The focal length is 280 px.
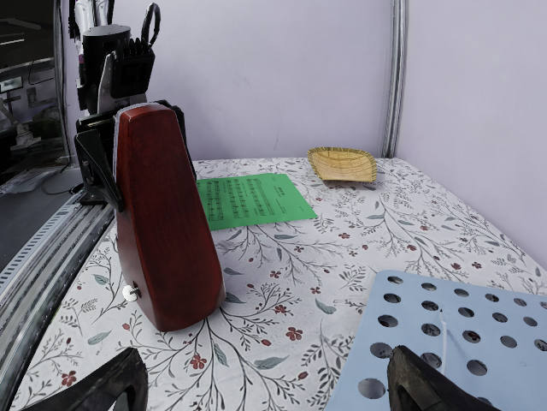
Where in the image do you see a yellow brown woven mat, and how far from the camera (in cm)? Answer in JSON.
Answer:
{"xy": [335, 157], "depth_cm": 71.8}

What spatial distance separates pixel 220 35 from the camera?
653mm

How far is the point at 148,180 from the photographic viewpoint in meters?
0.194

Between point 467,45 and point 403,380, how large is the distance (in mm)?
696

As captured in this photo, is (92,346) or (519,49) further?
(519,49)

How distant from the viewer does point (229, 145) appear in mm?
795

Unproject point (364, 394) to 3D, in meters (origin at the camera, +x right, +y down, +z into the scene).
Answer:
(0.076, 0.158, 0.192)

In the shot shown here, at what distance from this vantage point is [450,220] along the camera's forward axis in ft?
1.490

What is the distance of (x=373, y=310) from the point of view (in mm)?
251

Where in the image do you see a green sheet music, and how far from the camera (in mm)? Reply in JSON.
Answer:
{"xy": [267, 195], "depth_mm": 532}

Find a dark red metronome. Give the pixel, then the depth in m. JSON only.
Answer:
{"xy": [147, 157], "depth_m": 0.189}

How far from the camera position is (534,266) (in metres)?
0.313

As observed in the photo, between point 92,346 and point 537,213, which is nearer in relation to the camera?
point 92,346

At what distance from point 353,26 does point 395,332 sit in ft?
2.566

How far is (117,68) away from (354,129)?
747 millimetres

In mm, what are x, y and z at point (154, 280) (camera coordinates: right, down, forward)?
(-101, 63, 218)

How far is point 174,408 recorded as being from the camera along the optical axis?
0.584ft

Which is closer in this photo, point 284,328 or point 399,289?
point 284,328

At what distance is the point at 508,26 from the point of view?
1.086ft

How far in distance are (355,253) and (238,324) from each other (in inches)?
7.56
